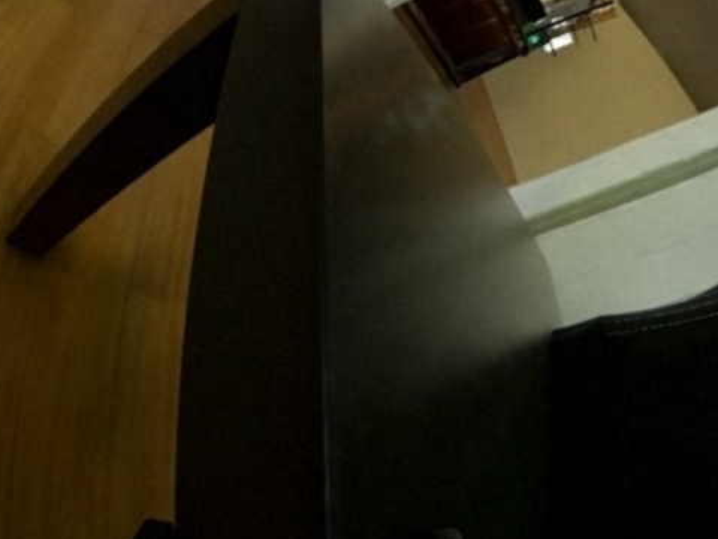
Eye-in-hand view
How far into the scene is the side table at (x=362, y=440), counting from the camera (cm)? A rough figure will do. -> 9 cm
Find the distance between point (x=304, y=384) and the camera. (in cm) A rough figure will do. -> 9 cm
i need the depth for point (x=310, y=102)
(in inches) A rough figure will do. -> 5 in
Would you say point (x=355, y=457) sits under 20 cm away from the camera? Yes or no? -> Yes
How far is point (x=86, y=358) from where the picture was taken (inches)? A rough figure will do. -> 17 in
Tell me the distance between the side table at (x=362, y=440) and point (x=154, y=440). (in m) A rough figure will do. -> 0.50 m
